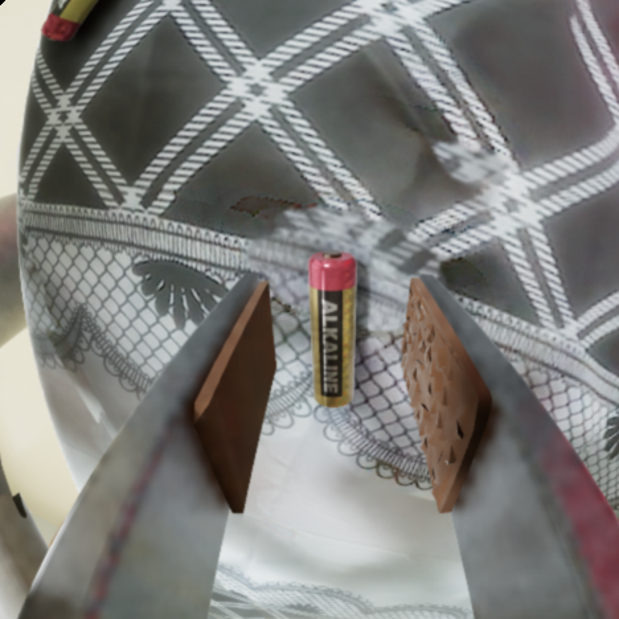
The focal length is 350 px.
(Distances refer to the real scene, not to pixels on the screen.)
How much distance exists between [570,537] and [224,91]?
4.74 inches

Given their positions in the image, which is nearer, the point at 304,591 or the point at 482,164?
the point at 482,164

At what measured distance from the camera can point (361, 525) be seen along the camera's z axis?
6.25 inches

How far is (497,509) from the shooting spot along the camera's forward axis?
33 mm

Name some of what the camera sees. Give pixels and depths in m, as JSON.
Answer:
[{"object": "gold battery", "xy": [332, 374], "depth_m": 0.107}]

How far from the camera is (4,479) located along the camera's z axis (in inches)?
3.96

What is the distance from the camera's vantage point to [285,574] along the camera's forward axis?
0.199 meters

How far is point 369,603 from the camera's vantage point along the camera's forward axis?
0.677 ft

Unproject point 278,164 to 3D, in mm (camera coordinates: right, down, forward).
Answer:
(-9, -43, 98)

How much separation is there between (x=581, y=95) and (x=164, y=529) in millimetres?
136

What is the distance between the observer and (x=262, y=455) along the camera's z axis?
147mm

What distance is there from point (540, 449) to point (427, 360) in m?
0.034

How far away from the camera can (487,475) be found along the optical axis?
0.037 meters

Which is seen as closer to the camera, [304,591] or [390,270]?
[390,270]

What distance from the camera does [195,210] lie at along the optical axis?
107 mm

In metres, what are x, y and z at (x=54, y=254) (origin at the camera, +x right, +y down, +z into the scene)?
(-0.106, -0.029, 0.122)

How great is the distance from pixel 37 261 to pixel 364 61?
0.474 ft
